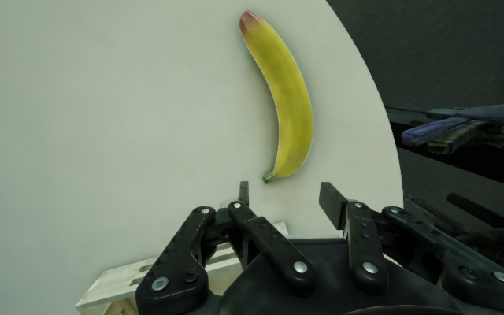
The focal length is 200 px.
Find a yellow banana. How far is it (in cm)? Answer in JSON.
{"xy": [284, 94], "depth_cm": 19.5}
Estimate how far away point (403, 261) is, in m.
0.110
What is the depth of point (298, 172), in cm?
25.7
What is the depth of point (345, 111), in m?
0.236
